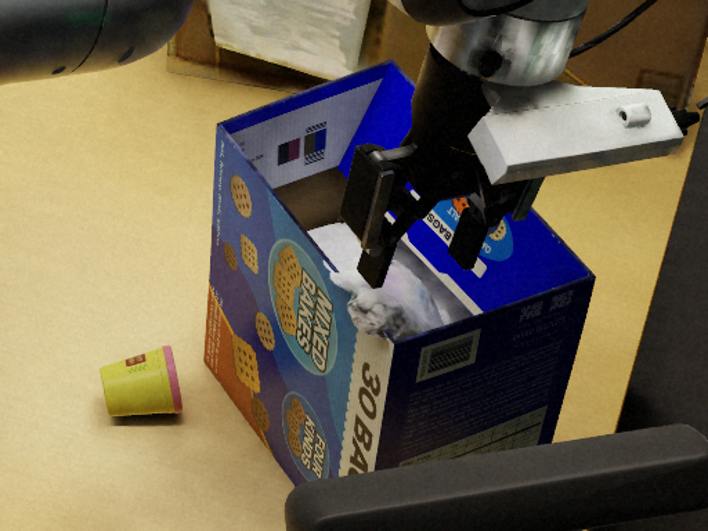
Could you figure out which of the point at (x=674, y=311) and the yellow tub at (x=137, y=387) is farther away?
My answer is the point at (x=674, y=311).

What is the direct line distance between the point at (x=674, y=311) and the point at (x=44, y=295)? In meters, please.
Close to 1.32 metres.

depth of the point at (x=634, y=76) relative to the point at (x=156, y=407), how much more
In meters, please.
Something like 0.26 metres.

